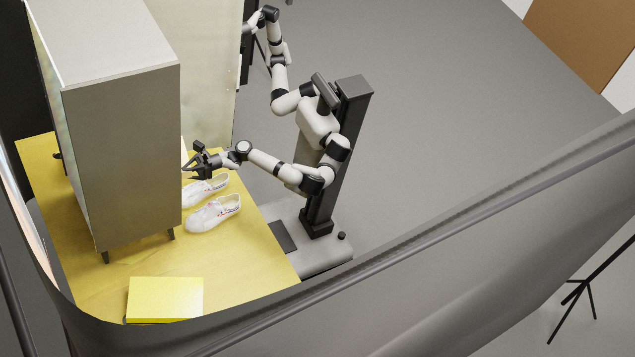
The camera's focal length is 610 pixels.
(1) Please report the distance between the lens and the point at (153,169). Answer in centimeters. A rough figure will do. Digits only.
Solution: 199
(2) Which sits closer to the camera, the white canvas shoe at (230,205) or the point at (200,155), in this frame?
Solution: point at (200,155)
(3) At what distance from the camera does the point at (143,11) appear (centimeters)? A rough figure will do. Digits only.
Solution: 180
